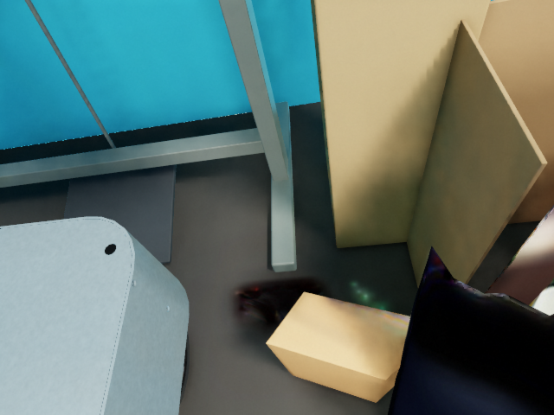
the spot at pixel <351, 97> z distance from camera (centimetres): 40
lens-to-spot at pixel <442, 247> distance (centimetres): 46
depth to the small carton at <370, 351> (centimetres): 39
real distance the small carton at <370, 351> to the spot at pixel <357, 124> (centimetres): 26
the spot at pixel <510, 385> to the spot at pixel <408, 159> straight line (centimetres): 30
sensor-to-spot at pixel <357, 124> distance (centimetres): 44
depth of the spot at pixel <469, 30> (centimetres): 32
